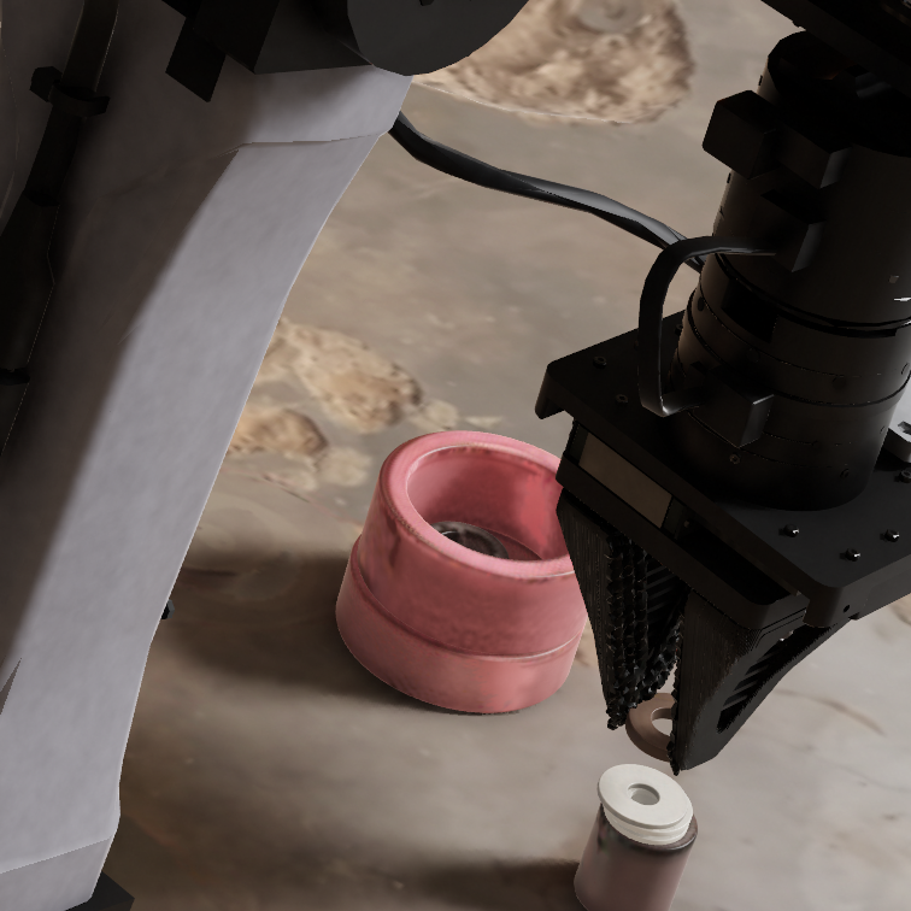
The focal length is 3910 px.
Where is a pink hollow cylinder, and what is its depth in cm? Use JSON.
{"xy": [394, 659], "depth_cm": 112.0}
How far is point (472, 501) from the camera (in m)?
1.16
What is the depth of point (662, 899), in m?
1.07
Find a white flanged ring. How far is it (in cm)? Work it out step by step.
Location: (644, 818)
Opposite edges: (600, 776), (684, 817)
Span in pixels = √((684 - 600)² + (817 - 776)²) = 93 px
Actual span ≈ 2.5 cm
Depth = focal length × actual span / span in pixels = 3910 × 2.5 / 93 = 105.1 cm
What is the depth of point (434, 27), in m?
0.68
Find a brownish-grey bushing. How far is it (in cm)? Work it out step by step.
Location: (641, 893)
Opposite edges: (585, 845), (680, 878)
Span in pixels = √((680 - 585)² + (878 - 845)²) = 101 px
Actual span ≈ 2.7 cm
Depth = focal length × actual span / span in pixels = 3910 × 2.7 / 101 = 104.5 cm
